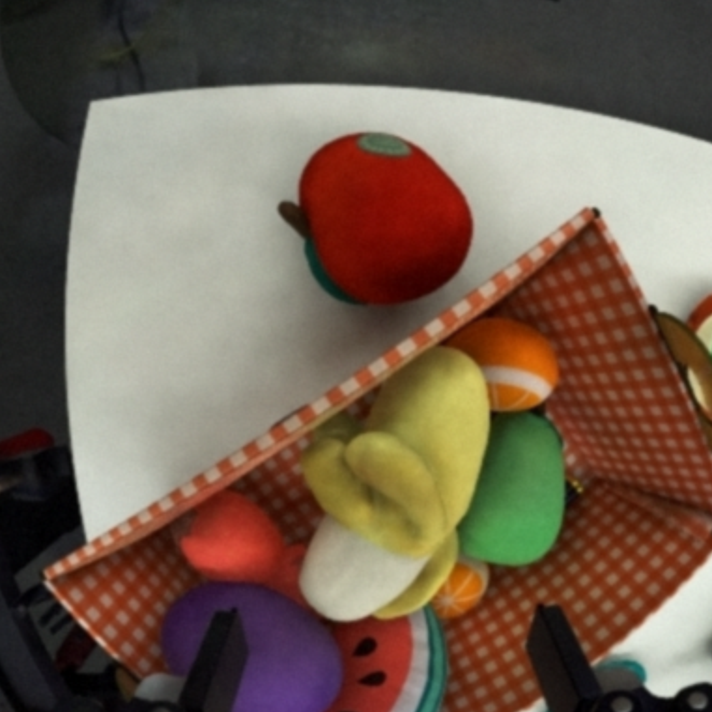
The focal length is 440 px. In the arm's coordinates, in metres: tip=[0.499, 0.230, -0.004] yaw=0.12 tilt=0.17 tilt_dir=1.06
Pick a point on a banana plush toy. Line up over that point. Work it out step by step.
Banana plush toy: pixel (421, 460)
Spot straight below the gripper: (378, 563)
Offset right in the image ≈ 0.013 m
Offset up in the image ≈ 0.047 m
Image right, in the arm's axes = (cos(yaw), sin(yaw)) = (cos(0.12), sin(0.12)) = (0.993, 0.120)
Image up, in the arm's axes = (-sin(yaw), cos(yaw)) = (-0.120, 0.993)
Move = offset right * image right + offset up * image up = 0.013 * (0.993, 0.120) + 0.047 * (-0.120, 0.993) = (0.007, 0.048) m
Target = tip + move = (0.499, 0.230) + (0.007, 0.048) = (0.506, 0.278) m
Length of the move = sqrt(0.007^2 + 0.048^2) = 0.049 m
Already lined up (within 0.02 m)? 0.049 >= 0.02, so no
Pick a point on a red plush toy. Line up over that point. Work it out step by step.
Red plush toy: pixel (387, 193)
Spot straight below the gripper: (378, 563)
Offset right in the image ≈ 0.003 m
Offset up in the image ≈ 0.138 m
Image right, in the arm's axes = (cos(yaw), sin(yaw)) = (cos(0.12), sin(0.12)) = (0.993, 0.120)
Image up, in the arm's axes = (-sin(yaw), cos(yaw)) = (-0.120, 0.993)
Move = offset right * image right + offset up * image up = 0.003 * (0.993, 0.120) + 0.138 * (-0.120, 0.993) = (-0.014, 0.137) m
Target = tip + move = (0.499, 0.230) + (-0.014, 0.137) = (0.485, 0.367) m
Length of the move = sqrt((-0.014)^2 + 0.137^2) = 0.138 m
Already lined up (within 0.02 m)? 0.138 >= 0.02, so no
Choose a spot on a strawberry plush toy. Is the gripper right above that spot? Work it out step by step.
Strawberry plush toy: pixel (228, 552)
Spot straight below the gripper: (378, 563)
Offset right in the image ≈ -0.061 m
Offset up in the image ≈ -0.007 m, after correcting for the viewing angle (in raw pixels, the point is above the landing spot)
Image right, in the arm's axes = (cos(yaw), sin(yaw)) = (cos(0.12), sin(0.12)) = (0.993, 0.120)
Image up, in the arm's axes = (-sin(yaw), cos(yaw)) = (-0.120, 0.993)
Move = offset right * image right + offset up * image up = -0.061 * (0.993, 0.120) + (-0.007) * (-0.120, 0.993) = (-0.060, -0.014) m
Target = tip + move = (0.499, 0.230) + (-0.060, -0.014) = (0.439, 0.216) m
Length of the move = sqrt((-0.060)^2 + (-0.014)^2) = 0.062 m
Lined up (within 0.02 m)? 0.062 >= 0.02, so no
